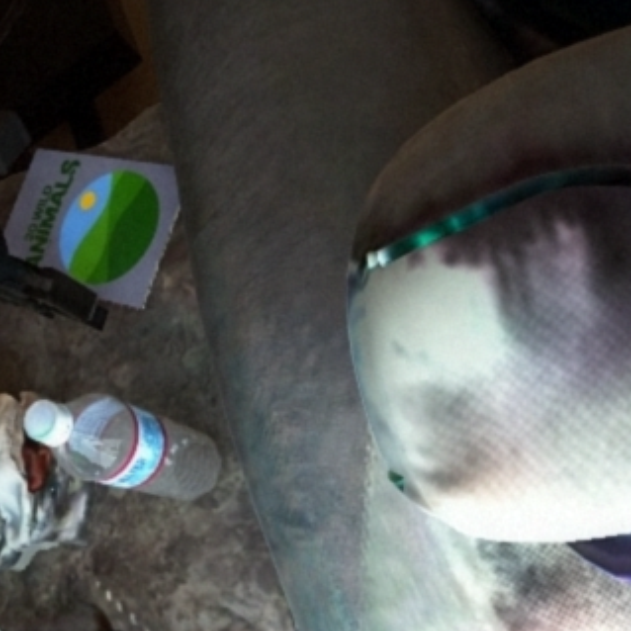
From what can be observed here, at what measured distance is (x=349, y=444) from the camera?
1.297ft

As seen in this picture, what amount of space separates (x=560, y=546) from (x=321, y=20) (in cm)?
38.9

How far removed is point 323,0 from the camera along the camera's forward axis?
530 mm

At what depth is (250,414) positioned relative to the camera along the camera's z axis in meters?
0.446

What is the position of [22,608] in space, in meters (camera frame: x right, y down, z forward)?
(-0.285, 0.287, 0.605)

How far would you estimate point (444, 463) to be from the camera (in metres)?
0.231

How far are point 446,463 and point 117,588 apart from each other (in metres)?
0.458

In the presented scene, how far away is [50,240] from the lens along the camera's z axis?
75.5 cm

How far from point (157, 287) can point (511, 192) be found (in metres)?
0.495

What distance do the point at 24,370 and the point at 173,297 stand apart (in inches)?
7.52

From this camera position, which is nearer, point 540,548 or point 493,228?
point 493,228

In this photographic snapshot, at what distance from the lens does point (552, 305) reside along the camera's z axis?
23.2cm

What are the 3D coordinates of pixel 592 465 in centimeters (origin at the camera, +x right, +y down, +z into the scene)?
(9.4, 5.3, 22.8)

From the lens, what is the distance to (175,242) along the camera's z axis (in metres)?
0.695

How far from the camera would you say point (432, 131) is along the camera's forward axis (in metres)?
0.300
